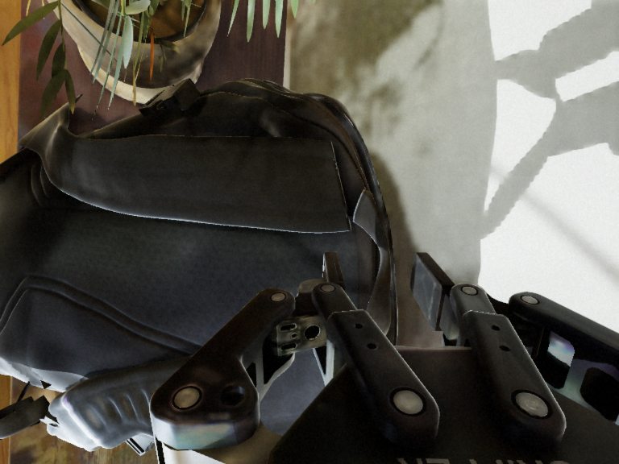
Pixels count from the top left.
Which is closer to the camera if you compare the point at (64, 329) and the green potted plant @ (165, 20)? Going with the point at (64, 329).
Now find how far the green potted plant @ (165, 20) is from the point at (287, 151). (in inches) 10.5 inches
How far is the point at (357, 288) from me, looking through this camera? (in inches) Depth: 8.0 inches.
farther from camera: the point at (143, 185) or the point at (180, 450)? The point at (143, 185), I'd say.
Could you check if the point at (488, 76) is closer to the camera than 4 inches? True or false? False.
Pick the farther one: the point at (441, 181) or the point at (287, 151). The point at (441, 181), it's more distant.
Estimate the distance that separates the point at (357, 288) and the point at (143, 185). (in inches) Close to 6.4 inches.
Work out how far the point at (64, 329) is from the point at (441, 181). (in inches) Approximately 13.5 inches.
